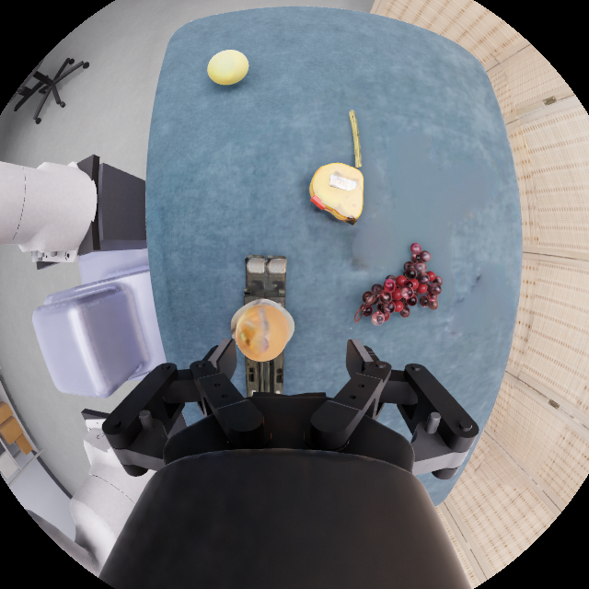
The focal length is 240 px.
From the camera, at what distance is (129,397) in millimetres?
77

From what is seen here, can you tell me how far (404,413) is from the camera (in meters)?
0.101

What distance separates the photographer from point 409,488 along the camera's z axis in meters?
0.029

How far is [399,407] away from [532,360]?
3.247 ft

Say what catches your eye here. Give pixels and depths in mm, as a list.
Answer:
- orange jelly cup [269, 318]: 273 mm
- yellow ball [226, 61]: 202 mm
- folded laptop stand [258, 271]: 314 mm
- yellow tape measure [340, 182]: 274 mm

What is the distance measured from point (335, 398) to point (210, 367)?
0.065 metres

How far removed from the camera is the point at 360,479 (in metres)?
0.029

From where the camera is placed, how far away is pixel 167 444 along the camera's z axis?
5.9 cm

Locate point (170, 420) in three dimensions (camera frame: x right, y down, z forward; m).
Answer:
(-0.060, 0.061, 0.093)

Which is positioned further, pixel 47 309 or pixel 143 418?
pixel 47 309

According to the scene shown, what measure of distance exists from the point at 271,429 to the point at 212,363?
2.44 inches

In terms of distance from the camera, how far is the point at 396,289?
0.992 ft

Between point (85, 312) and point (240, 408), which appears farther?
point (85, 312)

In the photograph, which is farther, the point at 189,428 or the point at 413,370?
the point at 413,370

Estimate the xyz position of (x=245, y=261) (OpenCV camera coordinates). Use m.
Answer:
(-0.065, -0.043, 0.306)

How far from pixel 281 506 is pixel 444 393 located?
9.0 cm

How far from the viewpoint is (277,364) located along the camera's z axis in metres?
0.328

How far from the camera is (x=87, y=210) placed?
25.8 centimetres
